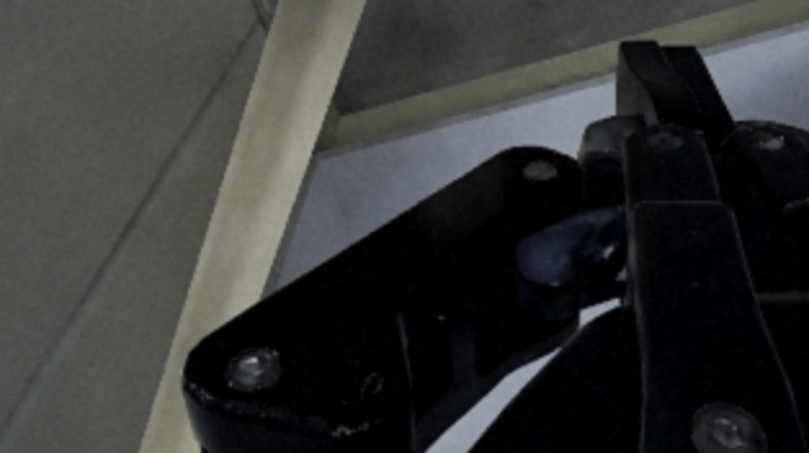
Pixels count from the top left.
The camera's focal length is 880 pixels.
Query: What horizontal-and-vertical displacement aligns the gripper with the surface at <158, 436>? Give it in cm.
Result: left 12.0 / down 11.4
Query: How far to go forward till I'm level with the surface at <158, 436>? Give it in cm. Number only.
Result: 2.5
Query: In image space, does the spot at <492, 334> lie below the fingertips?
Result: yes
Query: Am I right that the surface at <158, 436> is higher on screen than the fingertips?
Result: no
